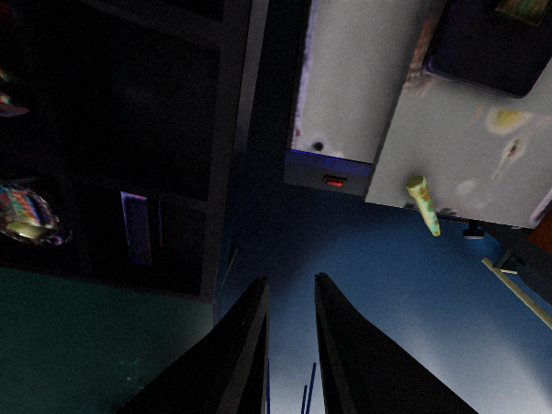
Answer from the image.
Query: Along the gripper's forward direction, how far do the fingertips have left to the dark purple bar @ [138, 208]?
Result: 5 cm
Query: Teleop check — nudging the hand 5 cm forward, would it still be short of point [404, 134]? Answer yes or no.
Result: Yes
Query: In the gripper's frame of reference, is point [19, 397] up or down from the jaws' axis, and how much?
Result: Down: 24 cm
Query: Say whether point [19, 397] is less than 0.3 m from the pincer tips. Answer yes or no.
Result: No
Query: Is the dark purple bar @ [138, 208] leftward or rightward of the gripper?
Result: Left
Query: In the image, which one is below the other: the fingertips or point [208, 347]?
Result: Point [208, 347]
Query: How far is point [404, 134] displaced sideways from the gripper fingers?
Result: Right: 7 cm
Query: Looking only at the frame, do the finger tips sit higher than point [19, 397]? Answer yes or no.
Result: Yes
